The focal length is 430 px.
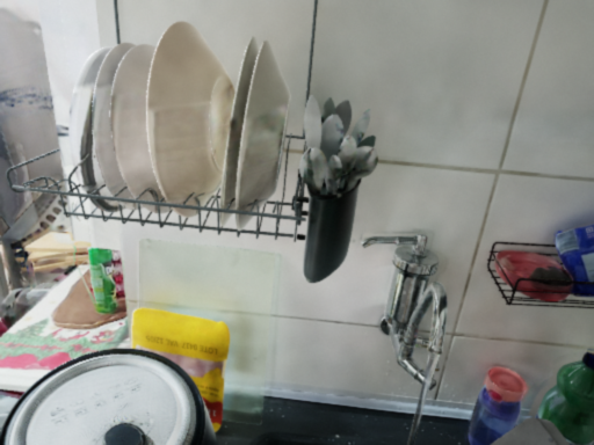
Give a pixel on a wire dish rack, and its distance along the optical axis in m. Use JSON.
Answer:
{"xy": [67, 214], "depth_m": 0.581}

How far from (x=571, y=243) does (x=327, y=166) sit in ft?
1.53

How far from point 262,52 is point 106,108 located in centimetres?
18.7

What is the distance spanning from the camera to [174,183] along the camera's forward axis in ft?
1.59

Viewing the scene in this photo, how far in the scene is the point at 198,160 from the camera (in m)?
0.49

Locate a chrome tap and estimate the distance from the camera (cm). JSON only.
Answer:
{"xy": [401, 308], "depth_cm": 74.9}

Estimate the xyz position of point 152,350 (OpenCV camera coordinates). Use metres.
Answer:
(-0.267, 0.237, 0.800)

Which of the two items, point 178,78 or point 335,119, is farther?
point 335,119

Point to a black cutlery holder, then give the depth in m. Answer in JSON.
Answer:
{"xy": [334, 227], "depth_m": 0.514}

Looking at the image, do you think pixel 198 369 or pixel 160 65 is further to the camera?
pixel 198 369

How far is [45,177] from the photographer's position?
0.50m

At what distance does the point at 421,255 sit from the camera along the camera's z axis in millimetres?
727

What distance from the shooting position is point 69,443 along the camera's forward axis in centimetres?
47.2

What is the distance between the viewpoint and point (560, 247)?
0.70m

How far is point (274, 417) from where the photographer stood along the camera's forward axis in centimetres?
90.0

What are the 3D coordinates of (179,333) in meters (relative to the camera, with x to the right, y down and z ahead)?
(-0.216, 0.203, 0.793)

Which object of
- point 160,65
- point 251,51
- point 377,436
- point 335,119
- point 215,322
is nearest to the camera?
point 160,65

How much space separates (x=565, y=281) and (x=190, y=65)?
60.5 centimetres

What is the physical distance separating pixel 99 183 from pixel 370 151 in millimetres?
331

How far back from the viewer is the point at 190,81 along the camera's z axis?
18.49 inches
